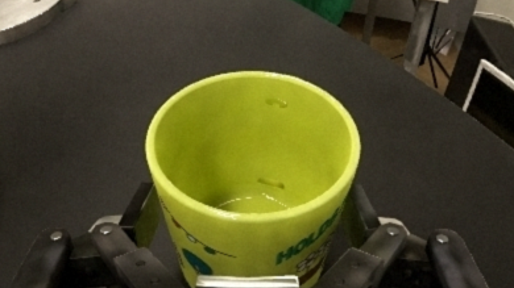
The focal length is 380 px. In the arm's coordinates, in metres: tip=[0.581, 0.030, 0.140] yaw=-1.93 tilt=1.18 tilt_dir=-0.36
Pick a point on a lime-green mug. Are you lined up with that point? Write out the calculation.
Lime-green mug: pixel (245, 184)
Spot straight below the gripper: (250, 234)
Gap right in the picture ~ -0.003 m
Gap up in the picture ~ 0.034 m
Picture right, in the arm's axes = (cos(yaw), sin(yaw)) = (cos(-1.93), sin(-1.93)) = (-0.352, -0.936)
Picture up, in the arm's axes = (-sin(yaw), cos(yaw)) = (0.936, -0.352)
Move = gap right * picture right + gap up * picture up = -0.003 * (-0.352, -0.936) + 0.034 * (0.936, -0.352) = (0.033, -0.009) m
Goal = tip + move = (0.581, 0.030) + (0.033, -0.009) = (0.614, 0.021) m
Length of the move = sqrt(0.033**2 + (-0.009)**2) = 0.034 m
Lined up (within 0.02 m)? 0.034 >= 0.02, so no
